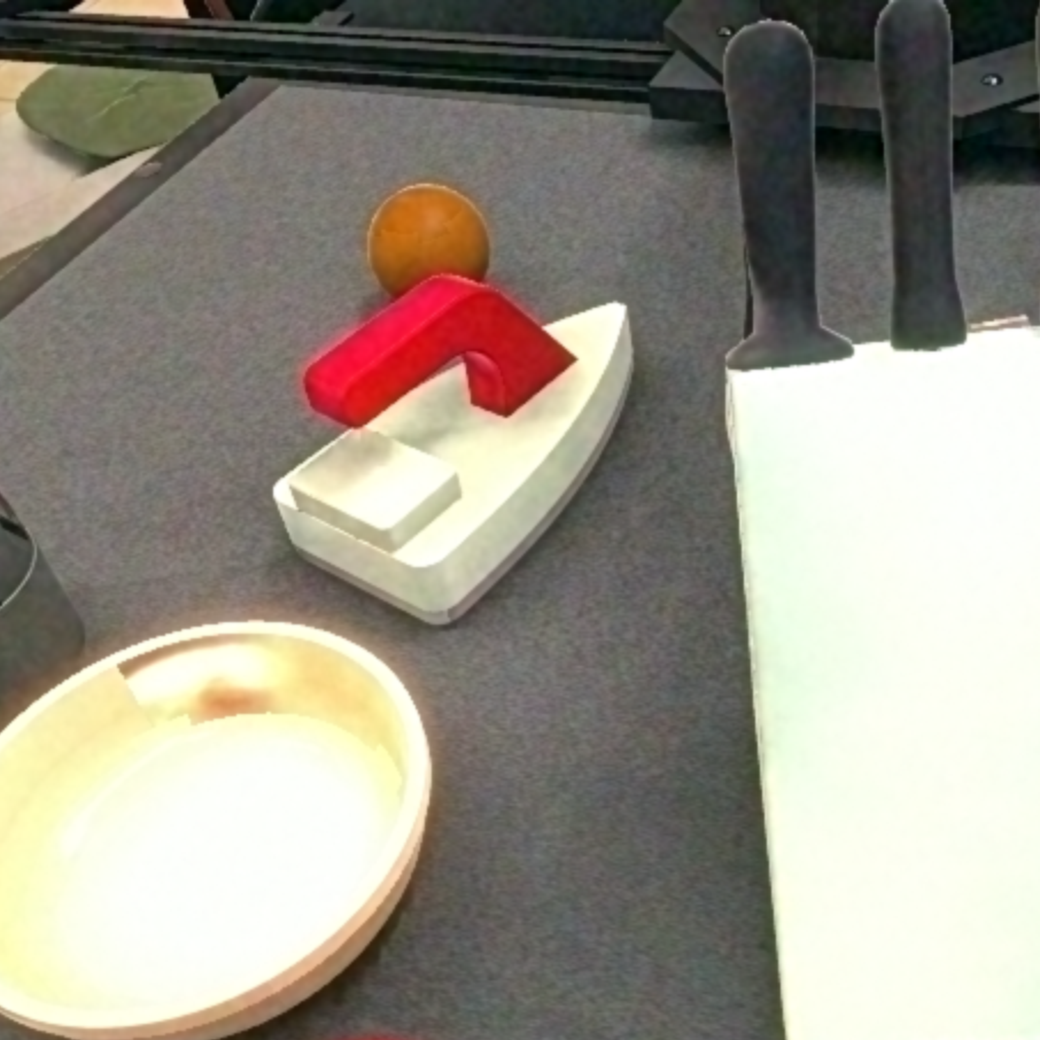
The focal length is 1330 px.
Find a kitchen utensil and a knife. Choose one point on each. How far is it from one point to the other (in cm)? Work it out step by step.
Kitchen utensil: at (784, 288), depth ~ 23.1 cm
Knife: at (901, 70), depth ~ 22.2 cm
Gap across the image ~ 3.9 cm
Depth gap = 23.1 - 22.2 = 0.9 cm
Distance = sqrt(gap across the image**2 + depth gap**2) = sqrt(3.9**2 + 0.9**2) = 4.0 cm
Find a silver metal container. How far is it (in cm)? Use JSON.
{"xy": [1, 666], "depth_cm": 36.9}
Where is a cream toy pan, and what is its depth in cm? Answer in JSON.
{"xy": [285, 841], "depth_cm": 33.6}
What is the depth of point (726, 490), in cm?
41.6
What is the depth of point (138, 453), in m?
0.462
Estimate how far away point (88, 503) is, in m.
0.445
